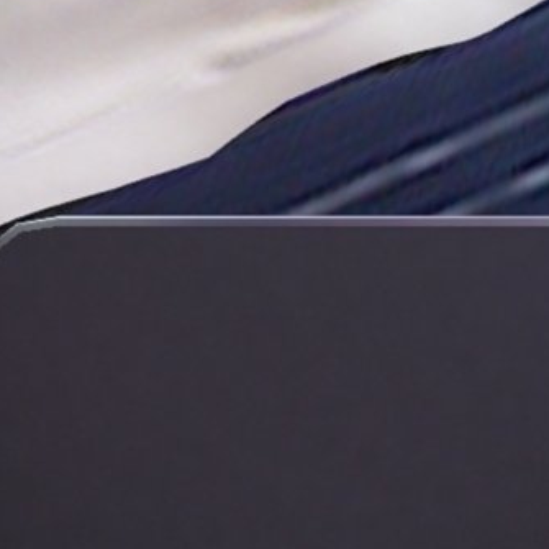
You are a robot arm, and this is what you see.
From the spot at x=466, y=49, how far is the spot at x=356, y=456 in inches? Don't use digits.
seven inches
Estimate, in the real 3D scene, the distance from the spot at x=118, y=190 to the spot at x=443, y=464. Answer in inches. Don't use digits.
seven inches
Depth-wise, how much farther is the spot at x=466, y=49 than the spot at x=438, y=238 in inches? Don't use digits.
five inches
